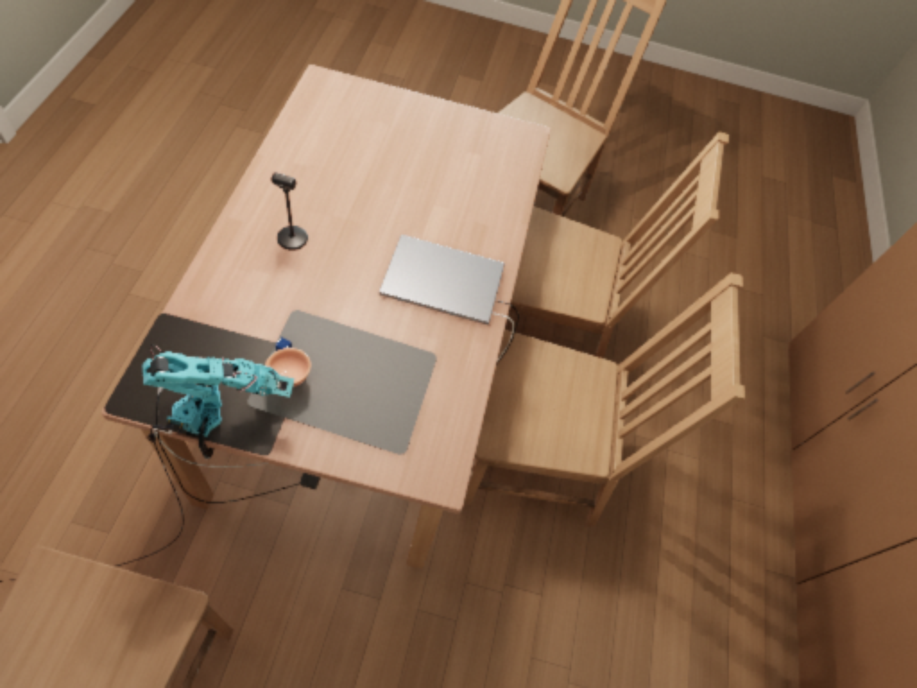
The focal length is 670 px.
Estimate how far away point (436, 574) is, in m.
2.16
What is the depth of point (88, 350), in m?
2.41
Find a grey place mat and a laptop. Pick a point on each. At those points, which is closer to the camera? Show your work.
Grey place mat: pixel (348, 387), depth: about 163.3 cm
Laptop: pixel (462, 289), depth: about 181.7 cm
Depths: 163.3 < 181.7
Closer to the camera: grey place mat
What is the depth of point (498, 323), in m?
1.79
